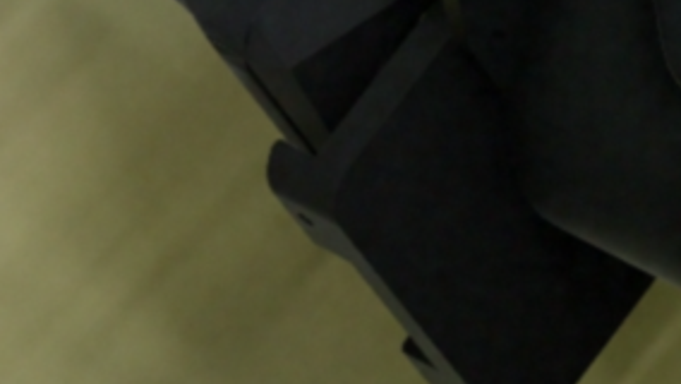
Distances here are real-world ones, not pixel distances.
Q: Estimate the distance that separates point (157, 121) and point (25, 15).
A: 26 mm
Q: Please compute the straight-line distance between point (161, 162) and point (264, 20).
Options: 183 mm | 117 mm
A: 117 mm
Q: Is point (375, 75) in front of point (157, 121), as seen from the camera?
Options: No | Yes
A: Yes
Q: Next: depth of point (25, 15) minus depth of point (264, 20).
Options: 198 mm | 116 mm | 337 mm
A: 116 mm
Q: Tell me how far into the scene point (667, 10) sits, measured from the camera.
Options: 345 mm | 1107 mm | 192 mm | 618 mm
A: 618 mm
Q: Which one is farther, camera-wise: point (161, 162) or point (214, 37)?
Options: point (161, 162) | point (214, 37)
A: point (161, 162)
